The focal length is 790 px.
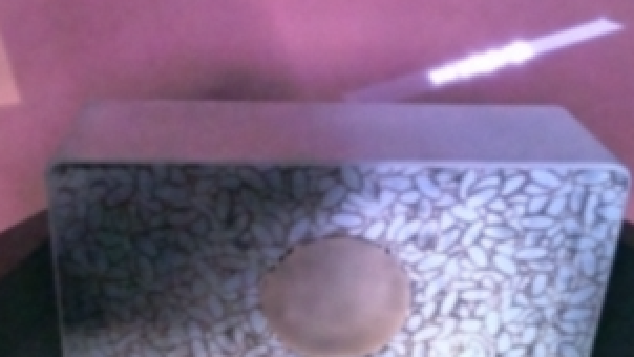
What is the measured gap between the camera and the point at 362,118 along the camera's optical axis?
105 mm

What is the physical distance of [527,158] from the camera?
0.313 ft

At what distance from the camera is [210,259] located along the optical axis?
96 millimetres

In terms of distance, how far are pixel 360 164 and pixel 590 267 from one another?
3.2 cm

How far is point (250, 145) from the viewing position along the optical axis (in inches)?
3.72

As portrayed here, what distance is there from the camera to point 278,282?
98mm

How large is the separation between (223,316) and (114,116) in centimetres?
2.9

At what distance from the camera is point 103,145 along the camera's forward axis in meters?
0.092

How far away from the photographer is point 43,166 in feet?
0.421

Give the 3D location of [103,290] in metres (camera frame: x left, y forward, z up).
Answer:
(0.027, 0.097, -0.014)

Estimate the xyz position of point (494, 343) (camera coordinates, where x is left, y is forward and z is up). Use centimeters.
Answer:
(-2.3, 10.5, -2.1)

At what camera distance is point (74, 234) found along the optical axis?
0.093 metres

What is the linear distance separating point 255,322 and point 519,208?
0.116 ft

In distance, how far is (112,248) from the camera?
0.309 feet

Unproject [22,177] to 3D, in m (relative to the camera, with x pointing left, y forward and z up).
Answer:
(0.050, 0.129, 0.000)
